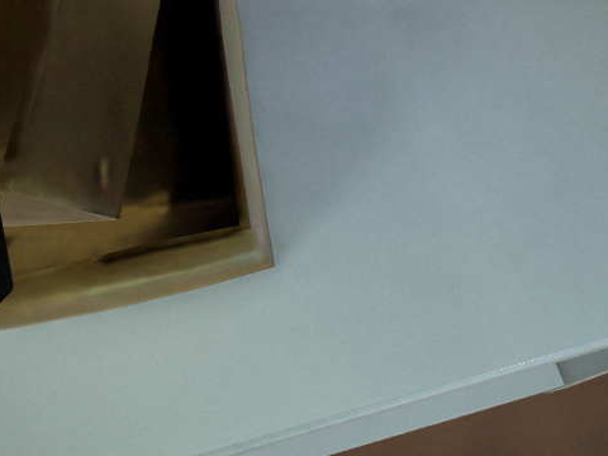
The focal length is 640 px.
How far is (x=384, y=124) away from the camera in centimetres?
44.1

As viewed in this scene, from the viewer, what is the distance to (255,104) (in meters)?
0.45

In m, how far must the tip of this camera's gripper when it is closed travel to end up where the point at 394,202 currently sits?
0.33

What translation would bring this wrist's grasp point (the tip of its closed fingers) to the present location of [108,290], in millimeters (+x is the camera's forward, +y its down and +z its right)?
(243, 34, -105)

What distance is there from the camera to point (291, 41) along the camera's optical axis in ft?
1.54

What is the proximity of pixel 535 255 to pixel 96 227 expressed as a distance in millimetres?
275

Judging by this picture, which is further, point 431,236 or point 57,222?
point 431,236

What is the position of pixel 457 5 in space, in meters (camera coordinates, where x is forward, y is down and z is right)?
(0.476, -0.166, 0.115)

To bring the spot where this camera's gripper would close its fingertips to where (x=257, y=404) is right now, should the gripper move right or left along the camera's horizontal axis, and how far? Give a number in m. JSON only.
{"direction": "left", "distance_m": 0.032}

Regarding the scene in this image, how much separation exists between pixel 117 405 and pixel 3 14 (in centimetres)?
22.9

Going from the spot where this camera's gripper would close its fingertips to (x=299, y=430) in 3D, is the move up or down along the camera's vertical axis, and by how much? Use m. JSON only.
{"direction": "down", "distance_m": 0.119}

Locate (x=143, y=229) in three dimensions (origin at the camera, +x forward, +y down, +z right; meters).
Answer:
(0.404, 0.001, -0.100)

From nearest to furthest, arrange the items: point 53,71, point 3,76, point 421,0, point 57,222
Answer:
point 53,71
point 57,222
point 3,76
point 421,0

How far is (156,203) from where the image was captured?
0.41 m

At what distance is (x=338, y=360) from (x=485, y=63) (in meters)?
0.24

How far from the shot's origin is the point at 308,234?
41.4 centimetres

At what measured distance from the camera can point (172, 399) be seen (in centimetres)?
38.0

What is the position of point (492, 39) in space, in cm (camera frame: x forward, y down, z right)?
(46.4, -13.8, 13.7)

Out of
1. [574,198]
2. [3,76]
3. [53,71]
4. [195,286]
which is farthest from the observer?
[574,198]

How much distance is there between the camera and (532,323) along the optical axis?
38.8 centimetres

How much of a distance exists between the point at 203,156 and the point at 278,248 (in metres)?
0.08

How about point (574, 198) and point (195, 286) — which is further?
point (574, 198)

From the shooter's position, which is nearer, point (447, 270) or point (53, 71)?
point (53, 71)

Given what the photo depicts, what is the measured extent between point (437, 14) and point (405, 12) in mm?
24

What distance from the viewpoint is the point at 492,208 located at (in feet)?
1.36

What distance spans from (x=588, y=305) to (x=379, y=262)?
0.13 metres

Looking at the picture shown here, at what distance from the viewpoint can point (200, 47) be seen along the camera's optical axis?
456 millimetres
